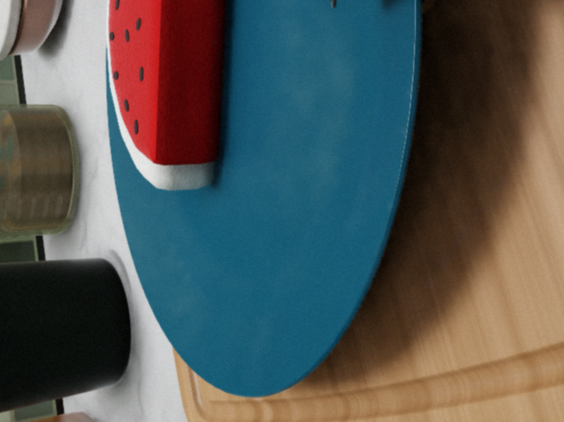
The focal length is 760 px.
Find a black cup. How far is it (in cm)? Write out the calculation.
Position in the image: (24, 319)
Edge pixels: (13, 262), (21, 407)
Apparent span = √((21 - 13)² + (407 - 262)²) = 145 px
Actual span ≈ 8.3 cm
Depth = focal length × actual span / apparent span = 760 × 8.3 / 145 = 43.5 cm
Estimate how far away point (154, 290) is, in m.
0.353
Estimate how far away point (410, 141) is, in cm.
18.6
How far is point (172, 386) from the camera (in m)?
0.411
